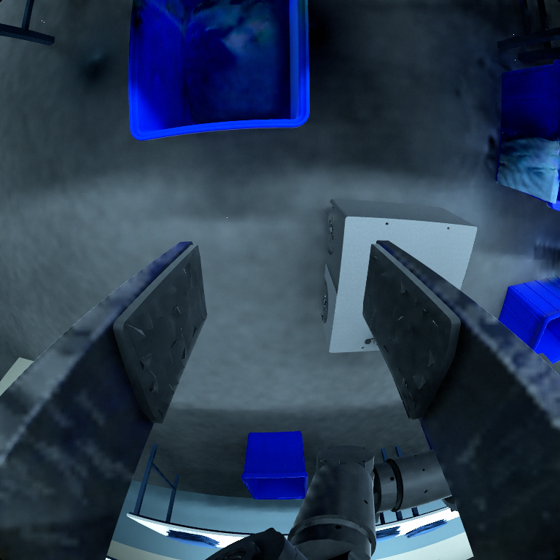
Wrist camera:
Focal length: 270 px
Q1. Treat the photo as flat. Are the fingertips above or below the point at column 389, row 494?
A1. above

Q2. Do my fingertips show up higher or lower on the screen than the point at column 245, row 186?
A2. lower

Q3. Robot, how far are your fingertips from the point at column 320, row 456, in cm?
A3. 36.1 cm

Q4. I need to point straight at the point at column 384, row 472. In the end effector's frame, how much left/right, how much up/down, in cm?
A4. 14.9 cm right and 34.3 cm down

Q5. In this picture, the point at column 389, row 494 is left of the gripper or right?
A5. right

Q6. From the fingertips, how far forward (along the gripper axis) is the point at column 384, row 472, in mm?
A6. 96 mm

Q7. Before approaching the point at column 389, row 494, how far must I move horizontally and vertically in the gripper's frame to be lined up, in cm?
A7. 15.1 cm right and 35.1 cm down

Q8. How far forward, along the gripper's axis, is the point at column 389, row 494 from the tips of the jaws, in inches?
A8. 2.4 in

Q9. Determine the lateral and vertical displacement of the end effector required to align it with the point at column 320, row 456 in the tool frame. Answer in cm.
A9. 5.7 cm right and 33.1 cm down

